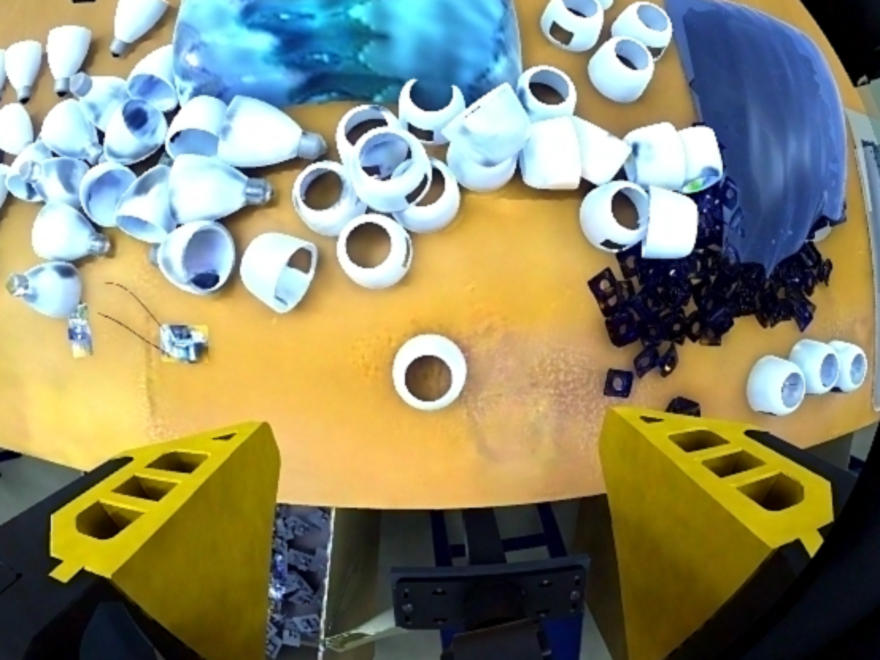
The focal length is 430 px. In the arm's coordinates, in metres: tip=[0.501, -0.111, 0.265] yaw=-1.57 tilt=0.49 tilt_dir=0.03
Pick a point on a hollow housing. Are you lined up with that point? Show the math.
Hollow housing: at (283, 291)
Going straight down, the gripper lands at: (439, 344)
Offset right in the image ≈ -0.146 m
Offset up in the image ≈ 0.051 m
Image right, in the arm's axes = (cos(yaw), sin(yaw)) = (cos(-1.57), sin(-1.57)) = (0.001, -1.000)
Image up, in the arm's axes = (-sin(yaw), cos(yaw)) = (1.000, 0.001)
Move = offset right * image right + offset up * image up = -0.146 * (0.001, -1.000) + 0.051 * (1.000, 0.001) = (0.051, 0.146) m
Target = tip + move = (0.501, -0.111) + (0.051, 0.146) = (0.552, 0.035) m
Length of the move = sqrt(0.051^2 + 0.146^2) = 0.155 m
Lined up (within 0.02 m)? 0.155 >= 0.02, so no
